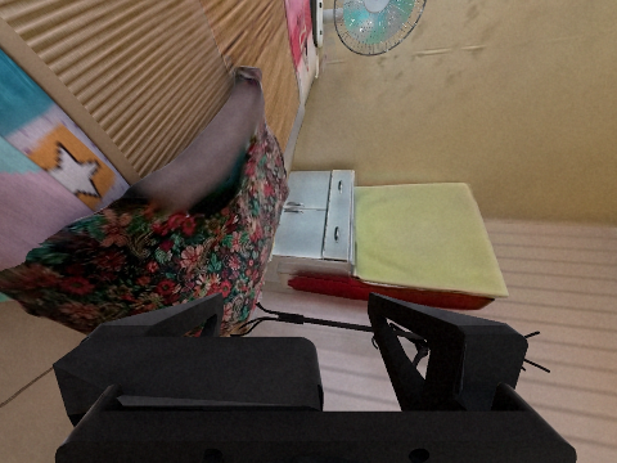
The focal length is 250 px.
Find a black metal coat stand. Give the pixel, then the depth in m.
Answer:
(300, 318), 1.544 m

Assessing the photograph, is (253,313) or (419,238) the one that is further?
(253,313)

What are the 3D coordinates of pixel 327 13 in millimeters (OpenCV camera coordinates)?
(72, -973, 1115)

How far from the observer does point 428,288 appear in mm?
1448

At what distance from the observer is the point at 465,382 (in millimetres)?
84

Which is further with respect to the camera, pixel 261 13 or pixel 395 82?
pixel 395 82

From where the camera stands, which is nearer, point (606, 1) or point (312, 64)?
point (312, 64)

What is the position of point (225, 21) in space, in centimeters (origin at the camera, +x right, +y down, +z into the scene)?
(-13.5, -33.4, 38.0)

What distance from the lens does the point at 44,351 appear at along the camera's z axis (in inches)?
22.46

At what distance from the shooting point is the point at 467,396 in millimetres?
83

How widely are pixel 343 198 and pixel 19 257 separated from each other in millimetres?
1665

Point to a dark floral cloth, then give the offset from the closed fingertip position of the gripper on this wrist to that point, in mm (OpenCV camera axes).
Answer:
[203,232], offset (-114, -43, 121)

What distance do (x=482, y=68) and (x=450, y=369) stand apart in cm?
182.5

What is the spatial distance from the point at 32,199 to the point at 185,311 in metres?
0.163

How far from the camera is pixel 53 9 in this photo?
156mm

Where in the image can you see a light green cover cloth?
(419, 229)

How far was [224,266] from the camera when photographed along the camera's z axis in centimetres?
33.2

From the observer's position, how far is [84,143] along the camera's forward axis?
18.0 cm

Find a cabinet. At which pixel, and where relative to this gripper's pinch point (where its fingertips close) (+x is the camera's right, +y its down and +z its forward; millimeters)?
[274, 263], offset (-229, 163, 1444)

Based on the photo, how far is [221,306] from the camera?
0.474ft

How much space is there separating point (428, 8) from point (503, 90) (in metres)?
0.636
